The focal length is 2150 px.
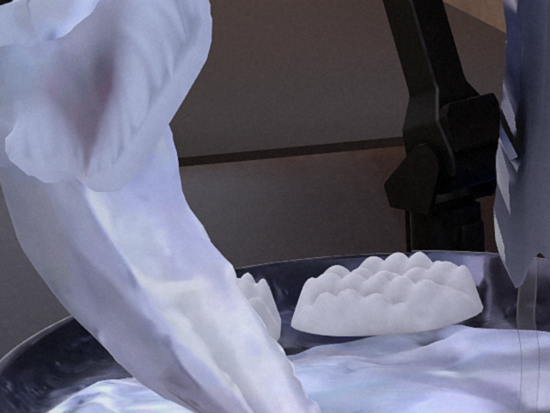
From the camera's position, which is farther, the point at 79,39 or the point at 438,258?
the point at 438,258

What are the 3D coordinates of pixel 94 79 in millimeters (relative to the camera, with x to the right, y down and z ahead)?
(-90, -63, 1073)

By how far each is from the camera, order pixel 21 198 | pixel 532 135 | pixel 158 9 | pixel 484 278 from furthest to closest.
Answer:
pixel 484 278, pixel 532 135, pixel 21 198, pixel 158 9

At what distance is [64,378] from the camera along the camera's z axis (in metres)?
1.496

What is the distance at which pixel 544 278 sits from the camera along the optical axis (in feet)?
5.202

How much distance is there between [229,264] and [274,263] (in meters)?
0.535

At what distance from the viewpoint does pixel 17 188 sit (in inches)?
47.22

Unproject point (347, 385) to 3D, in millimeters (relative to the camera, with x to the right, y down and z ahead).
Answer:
(47, 116, 1397)

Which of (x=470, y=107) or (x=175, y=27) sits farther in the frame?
(x=470, y=107)

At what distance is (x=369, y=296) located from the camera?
151.7cm

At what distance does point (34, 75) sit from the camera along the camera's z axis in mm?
1094

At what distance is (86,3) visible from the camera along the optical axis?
1071 mm

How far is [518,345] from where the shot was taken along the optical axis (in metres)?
1.459

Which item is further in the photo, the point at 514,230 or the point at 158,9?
the point at 514,230

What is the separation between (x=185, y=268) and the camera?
1117 mm

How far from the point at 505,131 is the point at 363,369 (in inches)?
9.63

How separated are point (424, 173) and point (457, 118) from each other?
0.180 ft

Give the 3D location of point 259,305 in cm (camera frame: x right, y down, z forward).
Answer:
(-1.1, 6.9, 150.8)

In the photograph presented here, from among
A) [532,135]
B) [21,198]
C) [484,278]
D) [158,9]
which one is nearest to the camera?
[158,9]

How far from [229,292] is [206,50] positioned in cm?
13.5

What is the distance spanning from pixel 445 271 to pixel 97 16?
0.553 m

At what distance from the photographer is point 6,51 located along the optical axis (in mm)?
1113

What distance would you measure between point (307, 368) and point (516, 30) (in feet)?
1.020
